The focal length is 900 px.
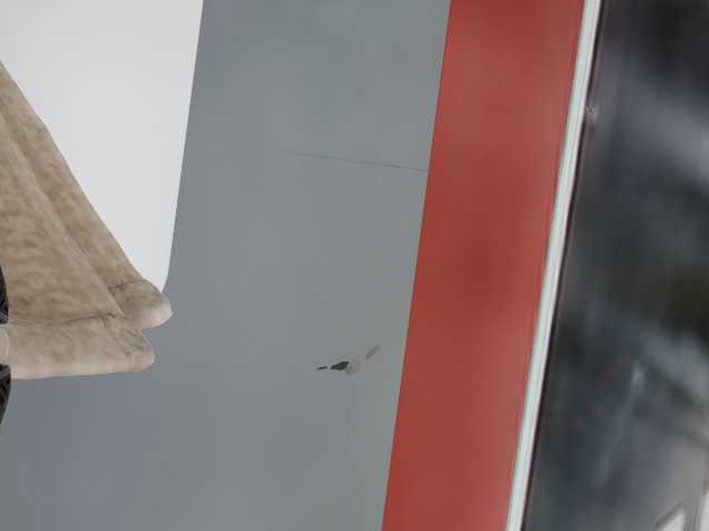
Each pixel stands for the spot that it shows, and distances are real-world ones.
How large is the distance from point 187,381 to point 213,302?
158mm

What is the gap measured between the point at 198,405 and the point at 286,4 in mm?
806

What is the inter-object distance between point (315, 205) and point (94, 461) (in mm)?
708

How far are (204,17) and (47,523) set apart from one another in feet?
3.008

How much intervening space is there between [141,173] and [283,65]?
1298 mm

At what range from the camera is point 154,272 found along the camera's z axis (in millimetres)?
550

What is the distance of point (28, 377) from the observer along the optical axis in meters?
0.213

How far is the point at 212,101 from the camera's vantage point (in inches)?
64.69

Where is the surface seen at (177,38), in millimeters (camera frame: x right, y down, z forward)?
(-105, -136, 533)

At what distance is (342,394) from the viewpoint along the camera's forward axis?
2153mm

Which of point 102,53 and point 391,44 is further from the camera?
point 391,44

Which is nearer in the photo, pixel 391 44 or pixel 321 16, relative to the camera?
pixel 321 16

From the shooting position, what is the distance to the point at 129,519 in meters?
1.658

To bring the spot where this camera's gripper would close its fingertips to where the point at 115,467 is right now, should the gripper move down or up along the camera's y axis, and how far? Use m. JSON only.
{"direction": "down", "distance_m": 0.346}

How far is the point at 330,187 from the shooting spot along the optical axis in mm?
1974

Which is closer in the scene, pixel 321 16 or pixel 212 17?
pixel 212 17

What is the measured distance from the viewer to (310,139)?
74.40 inches

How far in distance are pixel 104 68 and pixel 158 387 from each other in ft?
4.046

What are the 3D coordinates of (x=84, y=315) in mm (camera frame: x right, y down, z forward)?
(-74, 14, 247)

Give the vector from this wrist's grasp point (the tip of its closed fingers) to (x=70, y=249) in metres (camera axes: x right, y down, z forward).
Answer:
(-0.004, -0.022, 0.073)

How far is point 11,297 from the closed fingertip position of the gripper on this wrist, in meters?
0.050

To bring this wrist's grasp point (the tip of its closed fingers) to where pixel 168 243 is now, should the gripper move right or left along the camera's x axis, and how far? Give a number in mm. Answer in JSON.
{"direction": "left", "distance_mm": 35}

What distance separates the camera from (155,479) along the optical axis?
169.5 centimetres

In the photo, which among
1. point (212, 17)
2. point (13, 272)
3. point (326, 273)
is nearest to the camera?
point (13, 272)

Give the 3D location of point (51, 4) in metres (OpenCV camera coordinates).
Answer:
(-0.157, -0.135, 0.463)

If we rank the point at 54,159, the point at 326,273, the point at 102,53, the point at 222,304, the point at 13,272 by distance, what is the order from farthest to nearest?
the point at 326,273
the point at 222,304
the point at 102,53
the point at 54,159
the point at 13,272

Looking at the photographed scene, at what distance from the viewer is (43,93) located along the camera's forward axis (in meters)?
0.468
